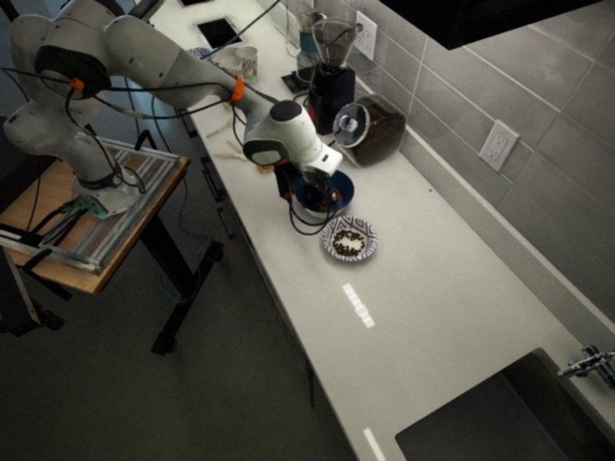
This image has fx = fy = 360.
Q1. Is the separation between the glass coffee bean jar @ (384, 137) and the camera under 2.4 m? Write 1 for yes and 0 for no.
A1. 1

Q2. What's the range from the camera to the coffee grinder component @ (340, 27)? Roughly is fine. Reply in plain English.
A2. The camera is 1.03 m from the coffee grinder component @ (340, 27).

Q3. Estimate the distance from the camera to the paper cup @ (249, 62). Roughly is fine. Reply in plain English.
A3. That's 1.40 m.

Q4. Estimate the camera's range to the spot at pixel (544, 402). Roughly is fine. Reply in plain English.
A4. Looks like 0.90 m.

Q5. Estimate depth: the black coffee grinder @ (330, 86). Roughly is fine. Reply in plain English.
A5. Roughly 1.13 m from the viewpoint.

